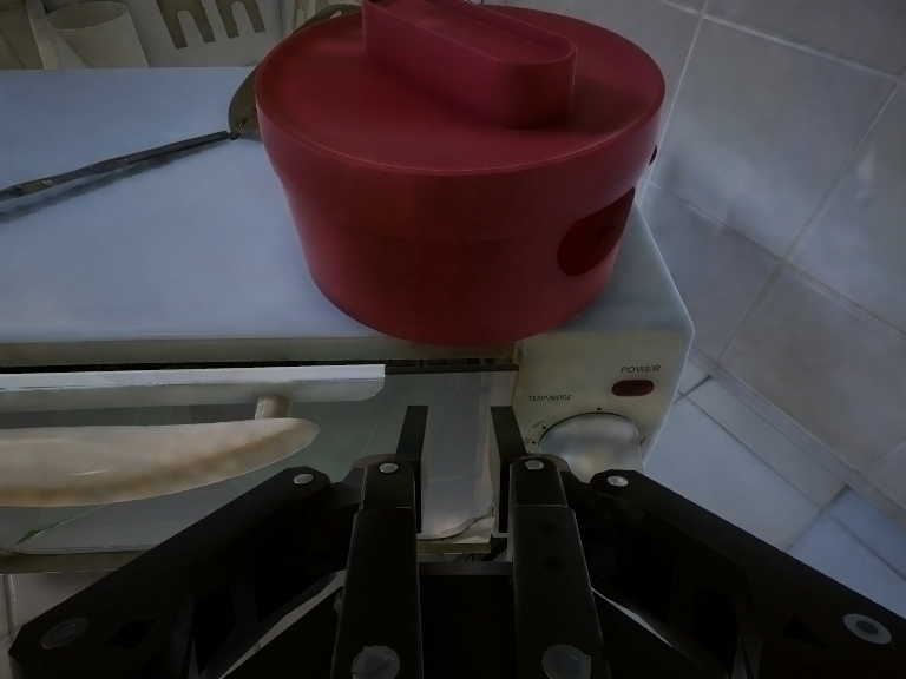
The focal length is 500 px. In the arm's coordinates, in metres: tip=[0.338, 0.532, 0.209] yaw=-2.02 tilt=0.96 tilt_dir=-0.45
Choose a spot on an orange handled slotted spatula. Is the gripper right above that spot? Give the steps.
Orange handled slotted spatula: at (242, 112)
Spot straight below the gripper: (456, 578)
Error right in the picture ≈ -0.105 m
Error up in the picture ≈ 0.163 m
Picture right, in the arm's axes = (cos(yaw), sin(yaw)) = (cos(-2.02), sin(-2.02)) = (-0.434, -0.901)
Picture up, in the arm's axes = (-sin(yaw), cos(yaw)) = (0.901, -0.434)
Move = error right × picture right + error up × picture up = -0.105 × (-0.434, -0.901) + 0.163 × (0.901, -0.434) = (0.192, 0.024) m
Target = tip + move = (0.338, 0.532) + (0.192, 0.024) = (0.530, 0.556) m
Distance to move = √(0.192² + 0.024²) = 0.193 m
Lined up (within 0.02 m)? 0.193 ≥ 0.02, so no
